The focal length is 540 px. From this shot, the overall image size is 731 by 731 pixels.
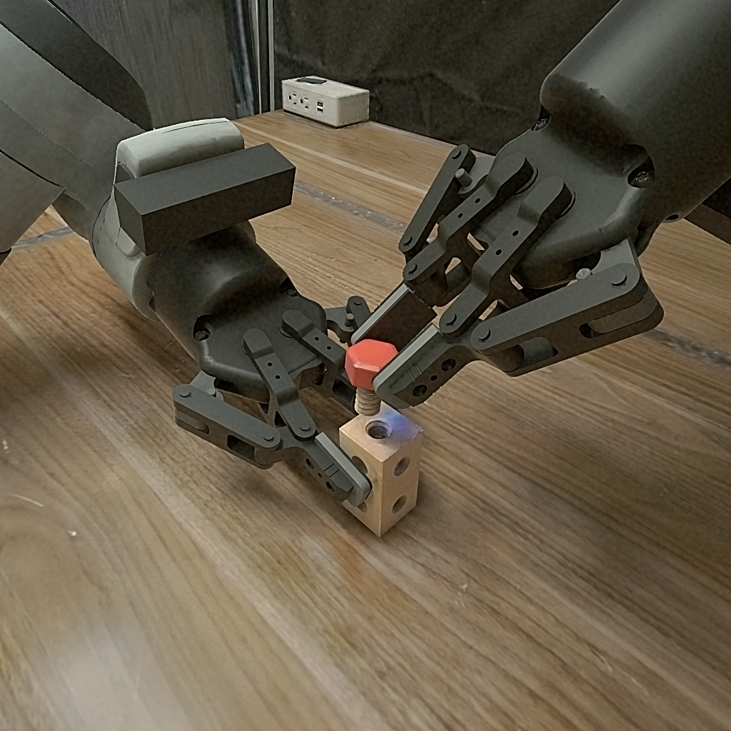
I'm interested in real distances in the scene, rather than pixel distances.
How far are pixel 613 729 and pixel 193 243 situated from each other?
0.305 metres

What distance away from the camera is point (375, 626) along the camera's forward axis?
253 mm

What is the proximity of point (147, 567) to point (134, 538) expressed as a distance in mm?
20

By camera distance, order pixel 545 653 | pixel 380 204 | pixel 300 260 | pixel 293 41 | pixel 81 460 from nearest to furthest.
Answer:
pixel 545 653 → pixel 81 460 → pixel 300 260 → pixel 380 204 → pixel 293 41

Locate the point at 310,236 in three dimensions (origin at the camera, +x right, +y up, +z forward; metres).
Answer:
(-0.057, 0.134, 0.562)

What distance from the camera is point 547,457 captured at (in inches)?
13.16

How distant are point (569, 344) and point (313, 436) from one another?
13.9cm

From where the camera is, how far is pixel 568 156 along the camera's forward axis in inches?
8.17

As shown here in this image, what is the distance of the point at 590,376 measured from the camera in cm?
39.4

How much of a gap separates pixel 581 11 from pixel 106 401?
25.86 inches

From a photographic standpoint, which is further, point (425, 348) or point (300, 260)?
point (300, 260)

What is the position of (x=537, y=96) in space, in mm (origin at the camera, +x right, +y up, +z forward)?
(223, 348, 701)

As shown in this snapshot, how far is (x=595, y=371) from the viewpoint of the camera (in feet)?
1.309

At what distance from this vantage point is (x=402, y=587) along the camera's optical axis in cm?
26.8

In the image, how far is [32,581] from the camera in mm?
268

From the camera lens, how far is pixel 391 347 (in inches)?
9.49

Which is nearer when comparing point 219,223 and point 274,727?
point 274,727
